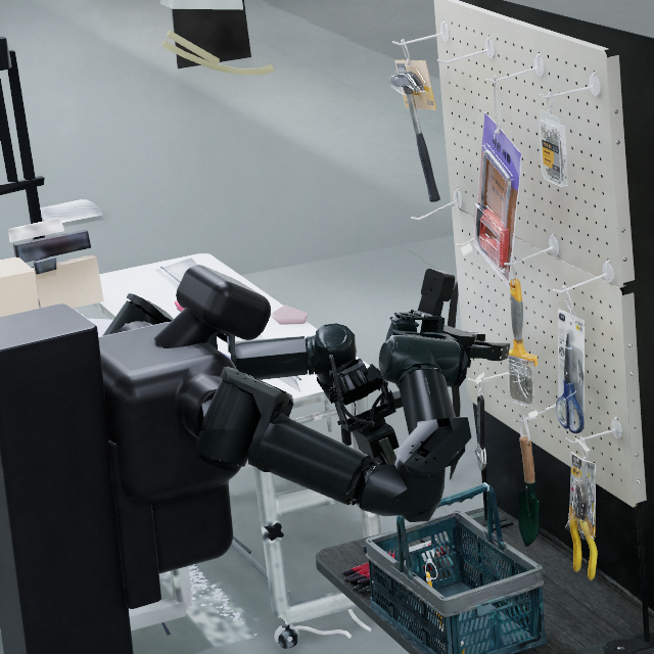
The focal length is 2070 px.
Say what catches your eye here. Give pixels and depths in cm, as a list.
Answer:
- grey blue basket (501, 625): 372.4 cm
- blue handled scissors (571, 385): 343.2 cm
- hammer (408, 73): 371.1 cm
- yellow handled pliers (587, 501): 351.2 cm
- hacksaw (493, 217): 354.4 cm
- scraper (516, 392): 361.0 cm

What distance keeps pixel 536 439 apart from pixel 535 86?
2.280ft

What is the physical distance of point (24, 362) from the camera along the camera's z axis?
124.21 inches

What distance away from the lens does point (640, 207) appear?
3.41 metres

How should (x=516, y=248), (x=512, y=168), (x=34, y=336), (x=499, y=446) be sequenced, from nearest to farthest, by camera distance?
(x=34, y=336) → (x=512, y=168) → (x=516, y=248) → (x=499, y=446)

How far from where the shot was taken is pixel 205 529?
3373 mm

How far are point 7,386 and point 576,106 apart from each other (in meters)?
1.02

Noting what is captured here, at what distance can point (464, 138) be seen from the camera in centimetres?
378.4

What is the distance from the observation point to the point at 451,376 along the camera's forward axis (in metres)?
3.28

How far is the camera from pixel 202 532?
3372 millimetres

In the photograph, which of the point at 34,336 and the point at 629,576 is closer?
the point at 34,336

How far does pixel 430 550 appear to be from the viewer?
3847mm

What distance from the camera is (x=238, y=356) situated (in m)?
3.86

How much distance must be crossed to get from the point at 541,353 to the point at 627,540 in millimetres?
372

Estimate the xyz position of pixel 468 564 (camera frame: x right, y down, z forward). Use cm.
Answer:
(26.3, 44.2, 385.6)

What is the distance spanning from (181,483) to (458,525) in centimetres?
75.2

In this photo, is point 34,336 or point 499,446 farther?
point 499,446

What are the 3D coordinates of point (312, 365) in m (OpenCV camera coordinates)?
(-0.028, 0.072, 3.866)
